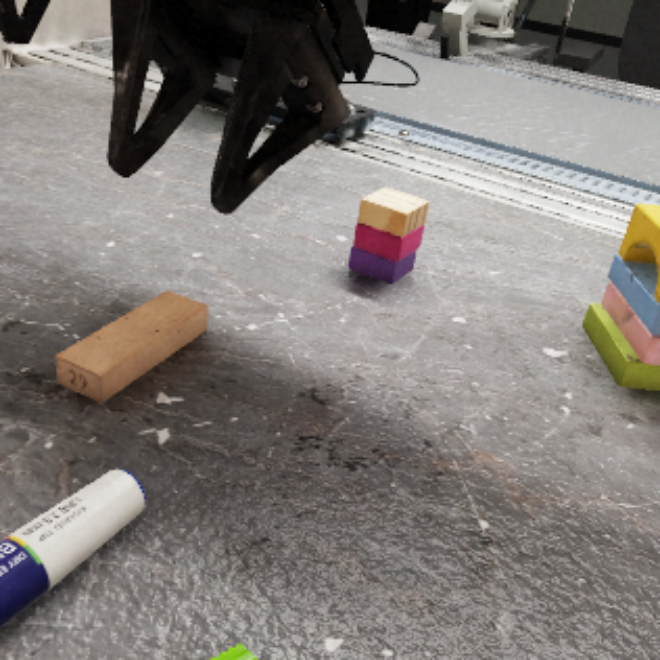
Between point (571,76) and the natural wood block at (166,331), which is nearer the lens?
The closer one is the natural wood block at (166,331).
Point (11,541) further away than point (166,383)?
Nope
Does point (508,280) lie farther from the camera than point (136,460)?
Yep
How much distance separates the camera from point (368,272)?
Somewhere near 43.9cm.
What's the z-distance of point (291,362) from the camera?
Its depth is about 35.2cm.
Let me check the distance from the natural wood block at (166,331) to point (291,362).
roughly 6.0cm
